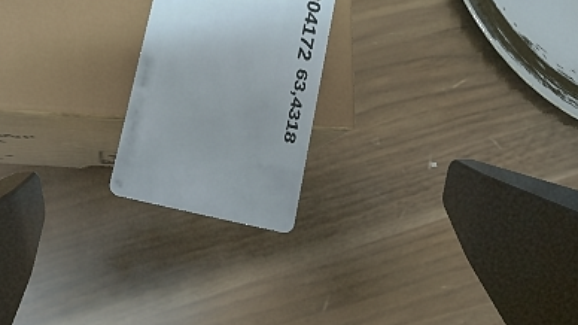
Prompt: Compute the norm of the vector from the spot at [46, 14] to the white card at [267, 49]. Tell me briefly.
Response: Straight line: 6.3 cm.

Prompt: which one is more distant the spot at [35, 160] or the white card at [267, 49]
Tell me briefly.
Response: My answer is the spot at [35, 160].

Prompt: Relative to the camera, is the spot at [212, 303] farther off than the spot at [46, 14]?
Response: Yes.

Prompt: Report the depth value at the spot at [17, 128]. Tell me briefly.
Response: Approximately 15.1 cm.

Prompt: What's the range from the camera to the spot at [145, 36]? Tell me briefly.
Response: I'd estimate 14.8 cm.

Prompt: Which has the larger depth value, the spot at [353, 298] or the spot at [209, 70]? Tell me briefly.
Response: The spot at [353, 298] is further away.

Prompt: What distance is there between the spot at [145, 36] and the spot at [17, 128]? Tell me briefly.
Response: ~4.8 cm

